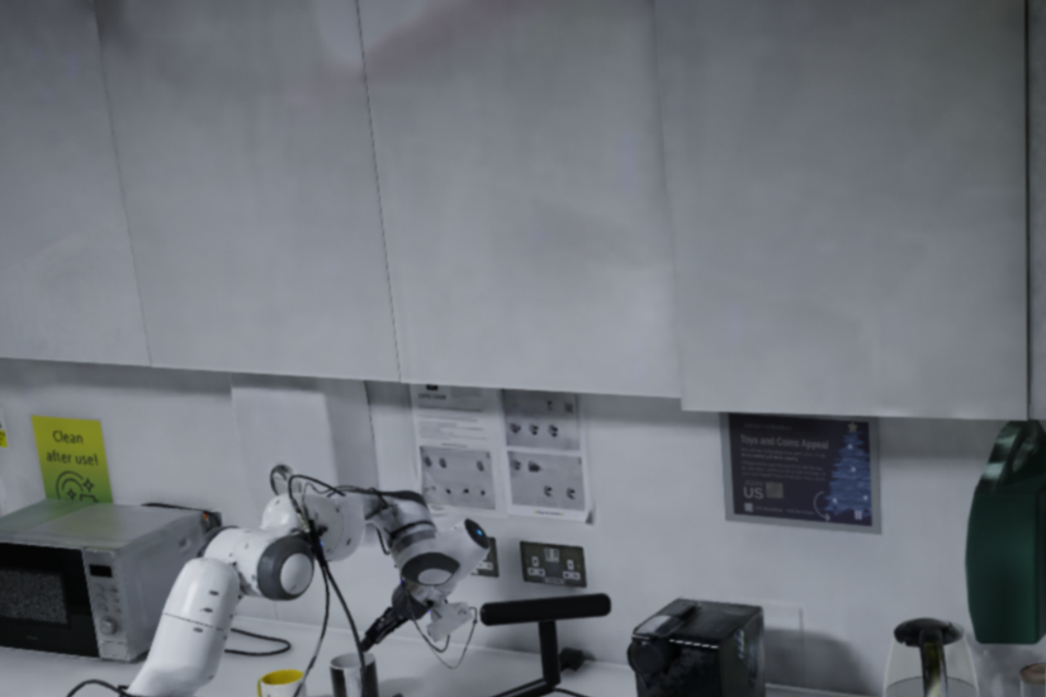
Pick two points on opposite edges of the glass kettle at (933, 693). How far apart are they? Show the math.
Actual size ~ 16.4 cm
Edge pixels: (884, 693), (978, 693)
Size in the image = 978 - 884 = 94 px
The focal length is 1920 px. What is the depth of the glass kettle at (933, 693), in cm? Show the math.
Depth = focal length * actual size / size in the image = 1920 * 16.4 / 94 = 335.0 cm
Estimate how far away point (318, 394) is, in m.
3.810
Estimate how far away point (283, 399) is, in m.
3.839
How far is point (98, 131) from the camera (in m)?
3.629
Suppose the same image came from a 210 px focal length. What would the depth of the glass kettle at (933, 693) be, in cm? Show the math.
Depth = focal length * actual size / size in the image = 210 * 16.4 / 94 = 36.6 cm
